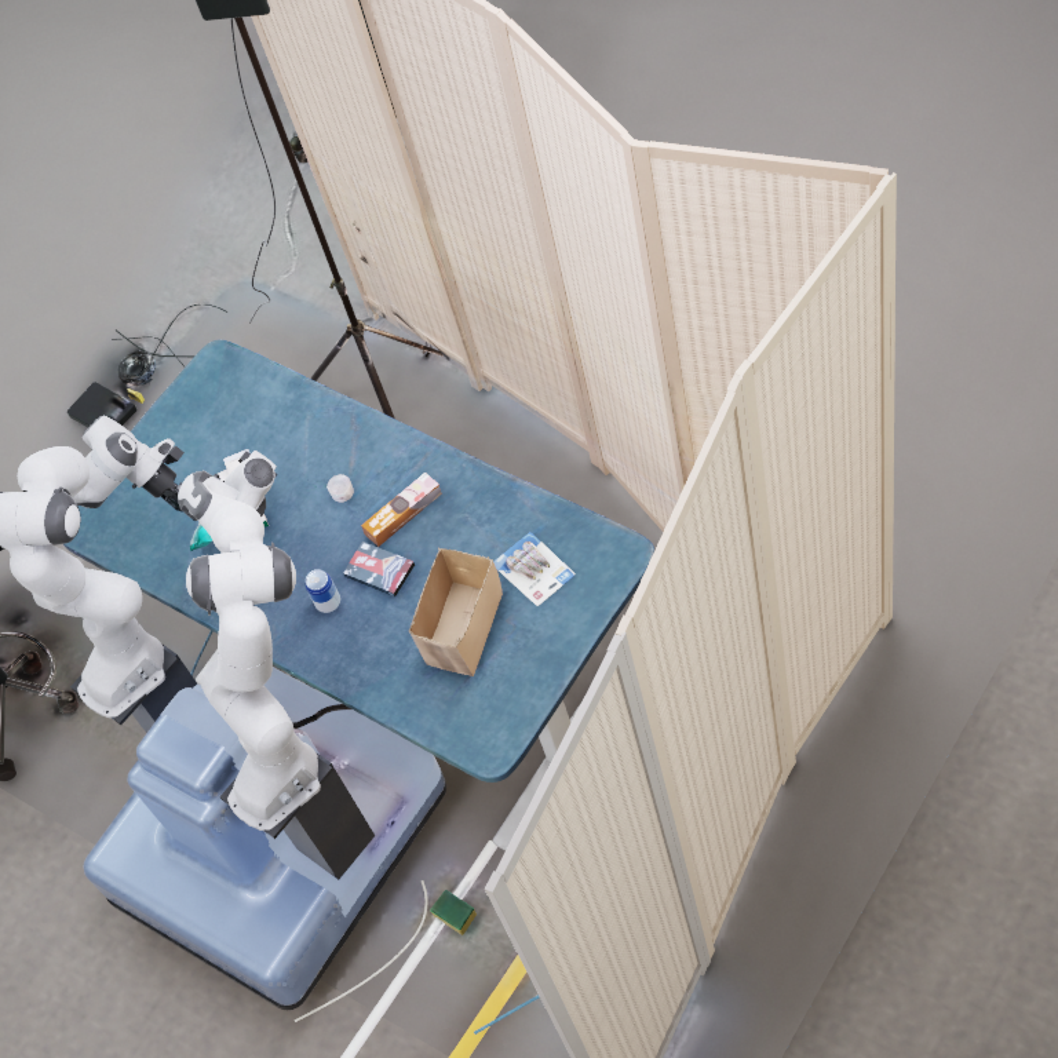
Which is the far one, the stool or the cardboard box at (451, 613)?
The stool
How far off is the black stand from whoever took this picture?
14.6 feet
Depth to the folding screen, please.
12.9 feet
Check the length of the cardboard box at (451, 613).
0.9 feet
